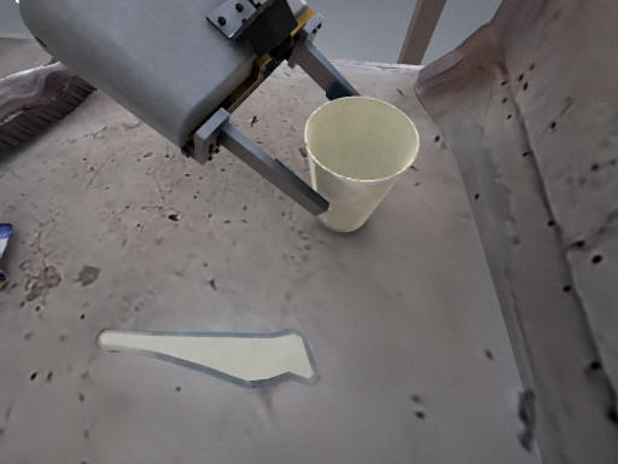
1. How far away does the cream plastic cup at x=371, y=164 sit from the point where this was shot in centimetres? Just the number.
23.8
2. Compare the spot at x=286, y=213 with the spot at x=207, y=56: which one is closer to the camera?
spot at x=207, y=56
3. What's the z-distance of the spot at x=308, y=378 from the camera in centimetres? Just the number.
20.6
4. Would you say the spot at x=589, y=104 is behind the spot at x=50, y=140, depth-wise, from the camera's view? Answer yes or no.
no
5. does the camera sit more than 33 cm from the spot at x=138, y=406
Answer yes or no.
no
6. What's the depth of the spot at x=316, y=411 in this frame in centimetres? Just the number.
19.6
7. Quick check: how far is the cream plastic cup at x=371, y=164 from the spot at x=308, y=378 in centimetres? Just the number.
20.7
